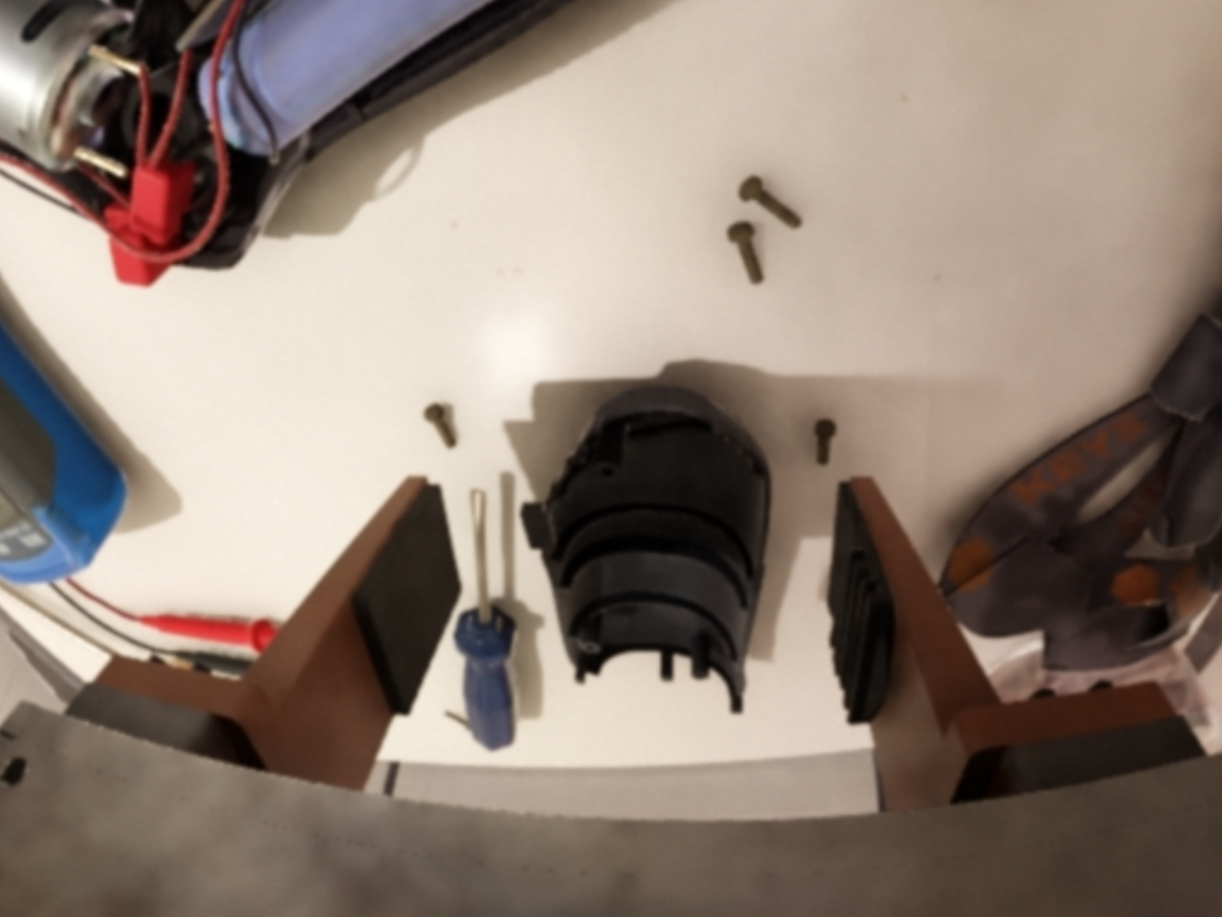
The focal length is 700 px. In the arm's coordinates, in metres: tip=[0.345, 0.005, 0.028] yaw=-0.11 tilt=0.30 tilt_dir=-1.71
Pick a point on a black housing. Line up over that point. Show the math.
Black housing: pixel (668, 544)
Where the gripper would land: (643, 454)
Error right in the picture ≈ 0.003 m
Error up in the picture ≈ -0.031 m
Picture right, in the arm's axes = (cos(yaw), sin(yaw)) = (cos(-0.11), sin(-0.11)) = (0.994, -0.110)
Picture up, in the arm's axes = (-sin(yaw), cos(yaw)) = (0.110, 0.994)
Move = error right · picture right + error up · picture up = 0.003 · (0.994, -0.110) + (-0.031) · (0.110, 0.994) = (0.000, -0.031) m
New position = tip + move = (0.345, 0.005) + (0.000, -0.031) = (0.345, -0.026) m
Distance to move = √(0.000² + (-0.031)²) = 0.031 m
Already lined up (within 0.02 m)? 0.031 ≥ 0.02, so no
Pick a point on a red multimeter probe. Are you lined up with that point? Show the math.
Red multimeter probe: pixel (260, 637)
Where the gripper would land: (643, 454)
Error right in the picture ≈ -0.138 m
Error up in the picture ≈ -0.085 m
Picture right, in the arm's axes = (cos(yaw), sin(yaw)) = (cos(-0.11), sin(-0.11)) = (0.994, -0.110)
Picture up, in the arm's axes = (-sin(yaw), cos(yaw)) = (0.110, 0.994)
Move = error right · picture right + error up · picture up = -0.138 · (0.994, -0.110) + (-0.085) · (0.110, 0.994) = (-0.147, -0.069) m
New position = tip + move = (0.345, 0.005) + (-0.147, -0.069) = (0.198, -0.064) m
Distance to move = √((-0.147)² + (-0.069)²) = 0.162 m
Lined up (within 0.02 m)? 0.162 ≥ 0.02, so no
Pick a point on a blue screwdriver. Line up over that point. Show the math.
Blue screwdriver: pixel (484, 627)
Where the gripper would land: (643, 454)
Error right in the picture ≈ -0.047 m
Error up in the picture ≈ -0.058 m
Picture right, in the arm's axes = (cos(yaw), sin(yaw)) = (cos(-0.11), sin(-0.11)) = (0.994, -0.110)
Picture up, in the arm's axes = (-sin(yaw), cos(yaw)) = (0.110, 0.994)
Move = error right · picture right + error up · picture up = -0.047 · (0.994, -0.110) + (-0.058) · (0.110, 0.994) = (-0.053, -0.052) m
New position = tip + move = (0.345, 0.005) + (-0.053, -0.052) = (0.292, -0.047) m
Distance to move = √((-0.053)² + (-0.052)²) = 0.074 m
Already lined up (within 0.02 m)? 0.074 ≥ 0.02, so no
